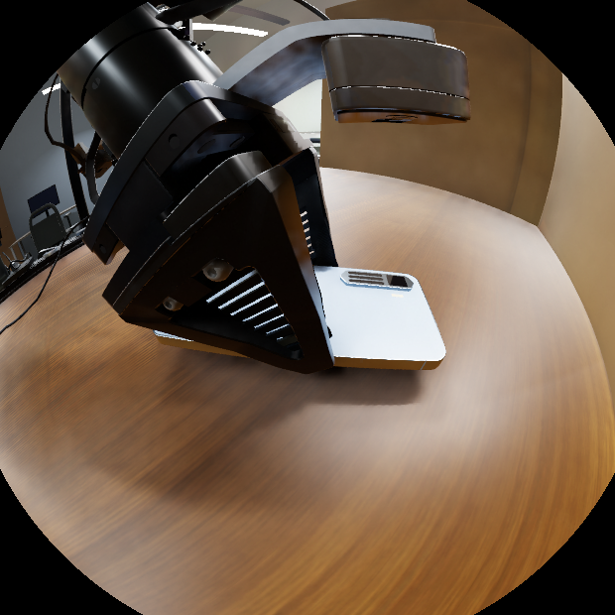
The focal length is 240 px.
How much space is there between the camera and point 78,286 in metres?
0.20

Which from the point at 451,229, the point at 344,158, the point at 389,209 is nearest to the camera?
the point at 451,229

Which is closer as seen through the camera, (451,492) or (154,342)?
(451,492)

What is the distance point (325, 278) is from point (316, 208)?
41mm

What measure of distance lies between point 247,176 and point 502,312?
0.20 m

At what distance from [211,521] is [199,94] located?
12.8 cm

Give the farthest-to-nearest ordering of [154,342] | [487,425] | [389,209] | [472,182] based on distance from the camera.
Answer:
[472,182] → [389,209] → [154,342] → [487,425]

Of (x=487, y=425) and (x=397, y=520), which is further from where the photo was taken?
(x=487, y=425)

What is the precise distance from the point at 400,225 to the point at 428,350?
238 millimetres

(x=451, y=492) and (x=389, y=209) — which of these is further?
(x=389, y=209)

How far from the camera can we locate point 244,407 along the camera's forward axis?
0.334ft

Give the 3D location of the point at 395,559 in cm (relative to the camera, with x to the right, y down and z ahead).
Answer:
(3.1, 9.0, 4.7)

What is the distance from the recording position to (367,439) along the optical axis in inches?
3.49

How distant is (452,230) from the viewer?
11.39 inches

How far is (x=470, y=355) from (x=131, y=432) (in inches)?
7.58

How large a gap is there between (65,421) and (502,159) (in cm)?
89.7

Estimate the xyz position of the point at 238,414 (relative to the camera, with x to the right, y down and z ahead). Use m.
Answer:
(-0.032, 0.049, 0.099)

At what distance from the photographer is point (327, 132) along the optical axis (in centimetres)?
72.0

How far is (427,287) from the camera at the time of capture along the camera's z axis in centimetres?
17.6

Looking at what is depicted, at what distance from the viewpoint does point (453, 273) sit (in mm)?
194

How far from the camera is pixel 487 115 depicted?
0.37 meters

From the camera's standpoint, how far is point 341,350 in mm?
99

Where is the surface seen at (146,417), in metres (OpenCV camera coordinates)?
(-0.081, 0.055, 0.092)
